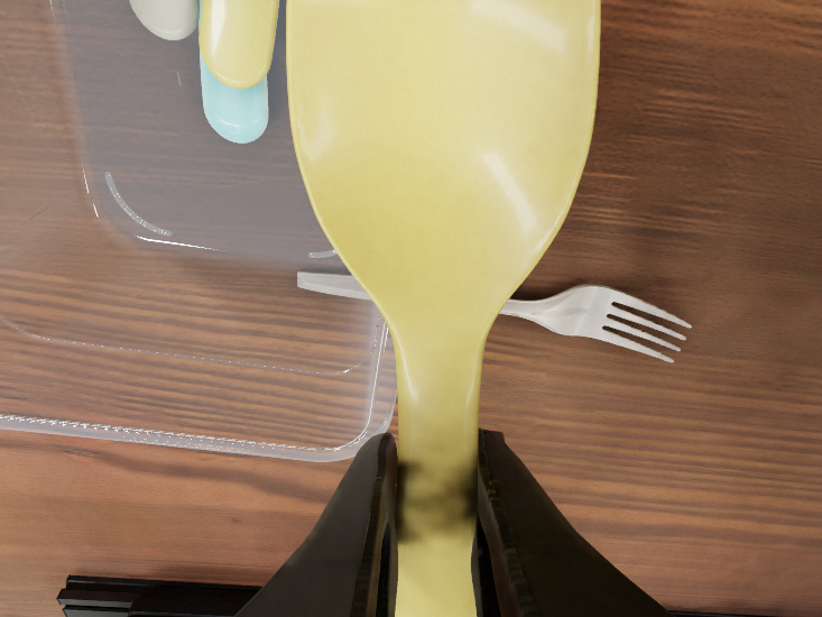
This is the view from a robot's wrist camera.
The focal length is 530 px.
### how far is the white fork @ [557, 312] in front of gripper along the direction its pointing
13.2 cm.

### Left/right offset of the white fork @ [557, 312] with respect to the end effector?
5.8 cm to the right.

